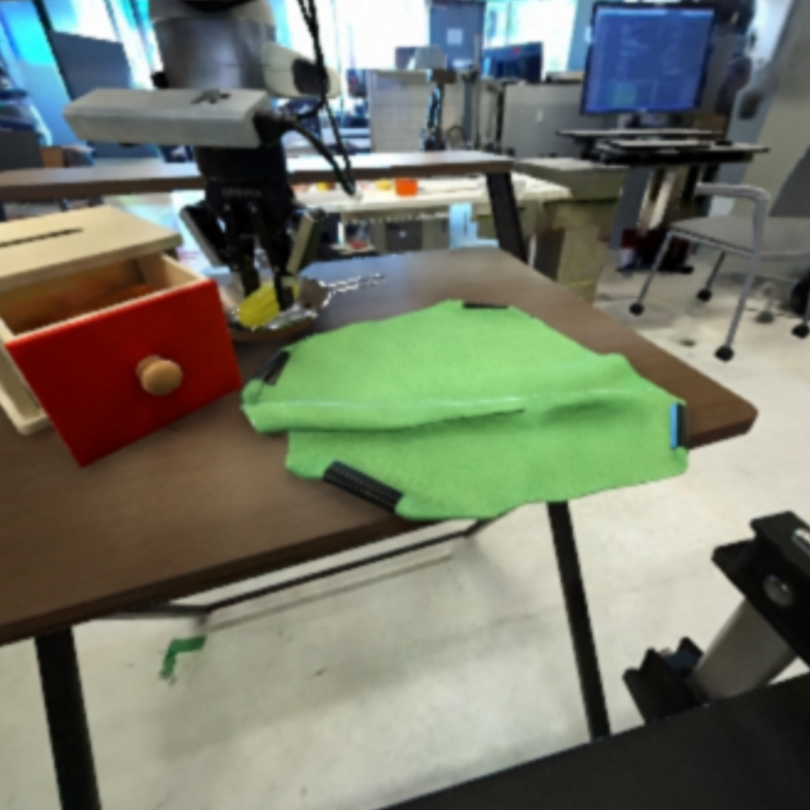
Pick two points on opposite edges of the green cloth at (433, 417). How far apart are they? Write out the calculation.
Actual size ≈ 27.8 cm
Edges: (288, 450), (634, 372)
Size in pixels = √((634 − 288)² + (450 − 372)²) = 355 px
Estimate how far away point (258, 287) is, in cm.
43.2
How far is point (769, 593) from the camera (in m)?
0.127
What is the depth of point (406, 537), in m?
1.012
